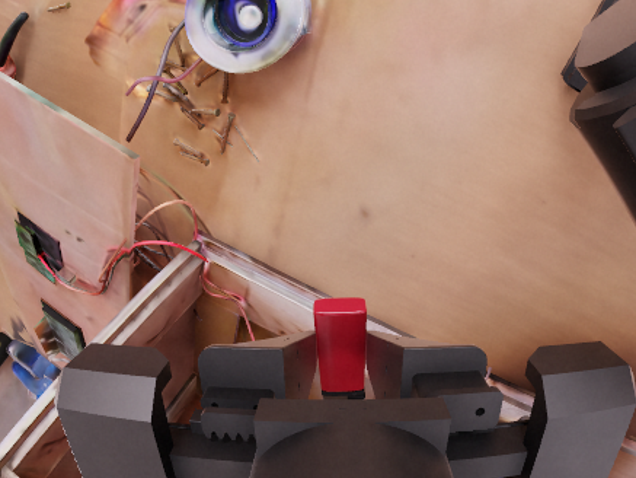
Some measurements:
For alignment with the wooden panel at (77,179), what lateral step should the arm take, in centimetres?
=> Left 19.9 centimetres
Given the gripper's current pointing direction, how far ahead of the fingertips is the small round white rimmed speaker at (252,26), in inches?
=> 2.1 inches
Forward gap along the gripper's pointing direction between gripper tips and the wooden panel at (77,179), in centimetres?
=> 9.0 centimetres
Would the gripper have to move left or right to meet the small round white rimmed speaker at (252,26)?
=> Left
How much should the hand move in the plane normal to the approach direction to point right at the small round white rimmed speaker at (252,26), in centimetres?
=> Left 5.3 centimetres; up 16.3 centimetres
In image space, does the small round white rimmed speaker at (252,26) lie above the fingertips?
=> Yes
